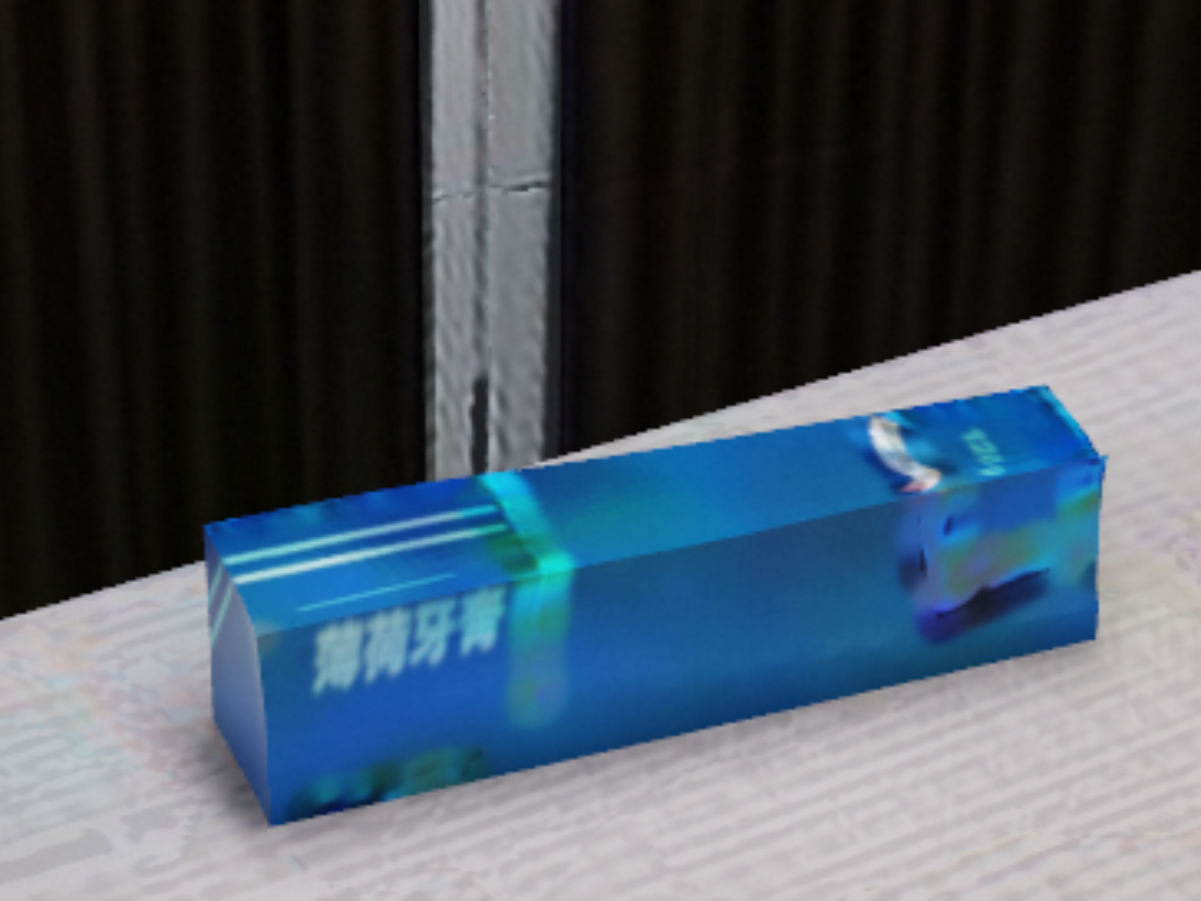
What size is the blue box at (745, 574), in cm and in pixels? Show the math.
Physical span ~ 20.5 cm
Edges: (211, 681), (1101, 503)
Apparent span = sqrt((1101 - 211)**2 + (681 - 503)**2) = 908 px
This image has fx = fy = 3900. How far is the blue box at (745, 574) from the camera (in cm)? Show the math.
Depth = focal length * physical span / apparent span = 3900 * 20.5 / 908 = 88.1 cm
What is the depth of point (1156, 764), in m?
0.863
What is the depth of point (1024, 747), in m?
0.865
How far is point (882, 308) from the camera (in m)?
1.411
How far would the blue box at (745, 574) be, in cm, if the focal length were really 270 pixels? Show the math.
Depth = focal length * physical span / apparent span = 270 * 20.5 / 908 = 6.1 cm
